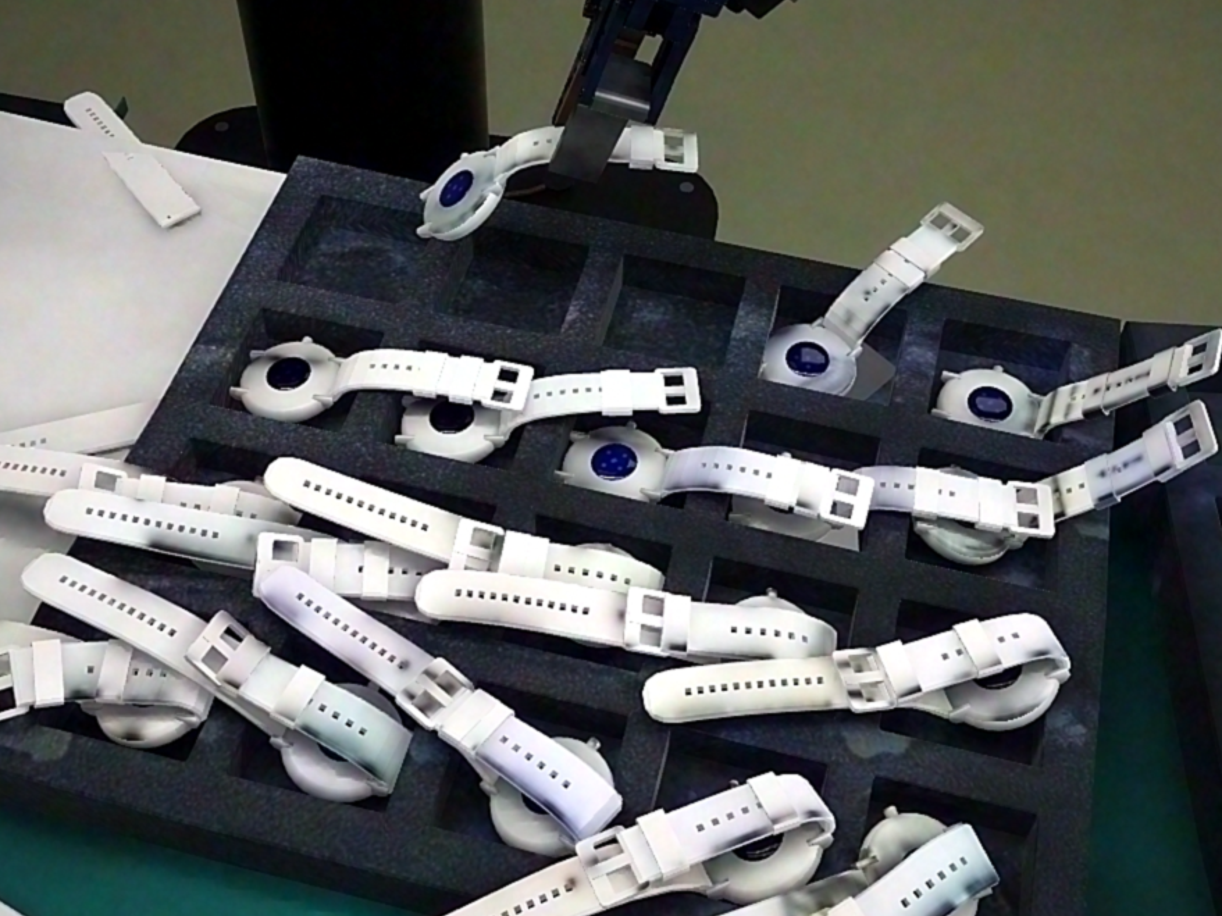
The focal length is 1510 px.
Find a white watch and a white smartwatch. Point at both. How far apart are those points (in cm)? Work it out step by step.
White watch: pixel (324, 734), depth ≈ 54.4 cm
White smartwatch: pixel (612, 462), depth ≈ 64.7 cm
Gap in the image plane ≈ 13.5 cm
Depth gap = 64.7 - 54.4 = 10.3 cm
Total distance = sqrt(gap in the image plane^2 + depth gap^2) = sqrt(13.5^2 + 10.3^2) = 17.0 cm
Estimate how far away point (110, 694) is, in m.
0.549
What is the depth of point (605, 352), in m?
0.677
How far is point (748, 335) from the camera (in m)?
0.686
